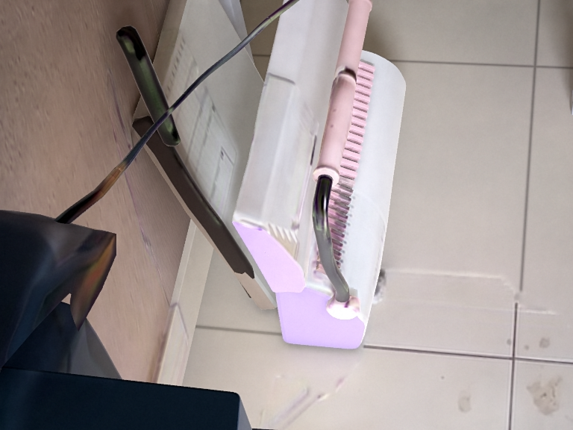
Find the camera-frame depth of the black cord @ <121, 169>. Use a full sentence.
From the viewpoint of this photo, the black cord @ <121, 169> is 0.62 m away.
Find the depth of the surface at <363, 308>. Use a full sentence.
From the viewpoint of this photo, the surface at <363, 308> is 1.29 m away.
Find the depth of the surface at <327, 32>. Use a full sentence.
From the viewpoint of this photo, the surface at <327, 32> is 1.33 m away.
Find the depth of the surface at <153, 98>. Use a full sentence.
From the viewpoint of this photo, the surface at <153, 98> is 1.10 m away.
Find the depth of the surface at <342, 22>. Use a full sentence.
From the viewpoint of this photo, the surface at <342, 22> is 1.37 m away.
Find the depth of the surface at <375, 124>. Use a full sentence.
From the viewpoint of this photo, the surface at <375, 124> is 1.40 m away.
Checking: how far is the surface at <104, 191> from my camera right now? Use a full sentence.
The camera sees the surface at <104, 191> at a depth of 0.60 m.
